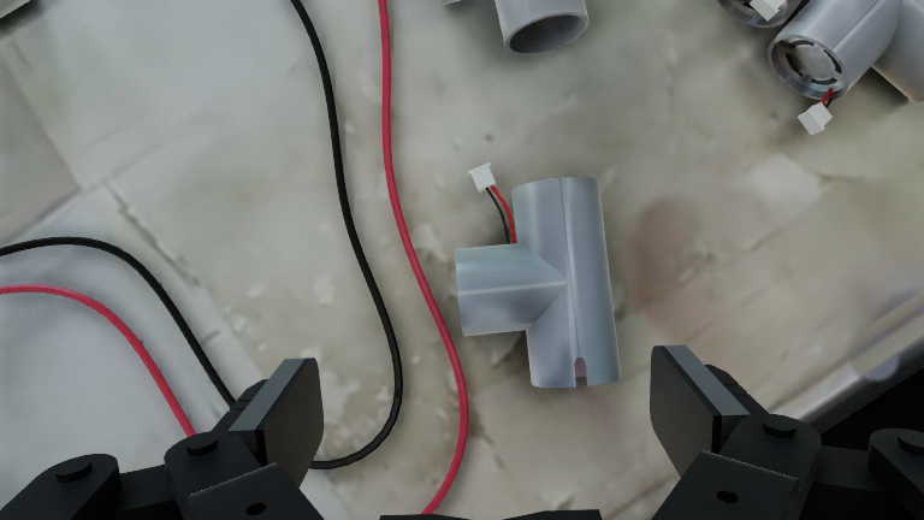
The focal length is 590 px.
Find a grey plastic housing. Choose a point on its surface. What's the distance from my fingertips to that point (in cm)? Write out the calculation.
Where the fingertips would meet: at (484, 380), depth ≈ 15.0 cm
Grey plastic housing: at (572, 307), depth ≈ 20.5 cm
Ahead = object depth − fingertip depth = 20.5 − 15.0 = 5.5 cm
Right of the fingertips ≈ 3.2 cm
Down from the fingertips ≈ -1.4 cm
Total distance = √(ahead² + right² + down²) = √(5.5² + 3.2² + (-1.4)²) = 6.5 cm
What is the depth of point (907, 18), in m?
0.207
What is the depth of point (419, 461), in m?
0.237
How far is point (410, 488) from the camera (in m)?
0.236
